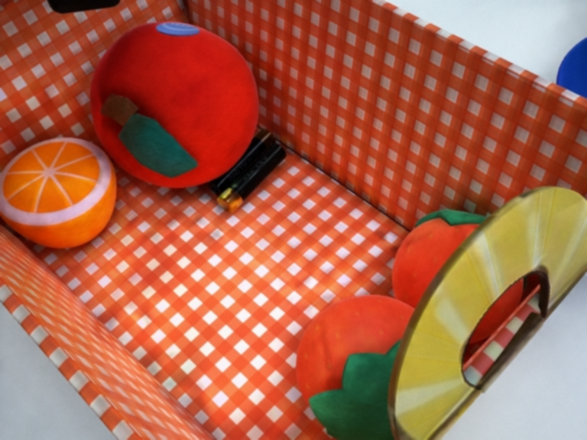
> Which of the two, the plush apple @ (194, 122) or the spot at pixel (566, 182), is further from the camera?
the plush apple @ (194, 122)
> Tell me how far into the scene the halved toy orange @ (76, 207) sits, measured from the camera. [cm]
~30.8 centimetres
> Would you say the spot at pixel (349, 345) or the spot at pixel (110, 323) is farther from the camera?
the spot at pixel (110, 323)
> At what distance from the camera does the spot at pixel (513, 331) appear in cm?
~18.4 centimetres
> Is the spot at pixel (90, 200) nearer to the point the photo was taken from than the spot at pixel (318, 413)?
no
